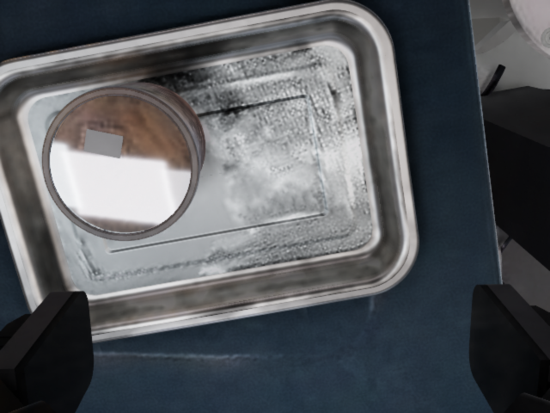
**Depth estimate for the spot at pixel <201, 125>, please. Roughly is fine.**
It's roughly 40 cm from the lens.

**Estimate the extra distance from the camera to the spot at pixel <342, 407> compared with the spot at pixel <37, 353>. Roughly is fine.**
Roughly 35 cm farther from the camera.

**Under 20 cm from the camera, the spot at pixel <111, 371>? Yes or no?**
No.

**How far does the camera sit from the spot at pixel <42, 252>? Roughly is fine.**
It's about 42 cm away.

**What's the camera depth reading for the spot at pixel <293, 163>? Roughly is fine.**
That's 41 cm.

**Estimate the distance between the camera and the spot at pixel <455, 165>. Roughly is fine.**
That's 42 cm.

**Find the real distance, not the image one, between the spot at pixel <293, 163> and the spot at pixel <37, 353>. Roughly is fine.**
Looks like 31 cm.

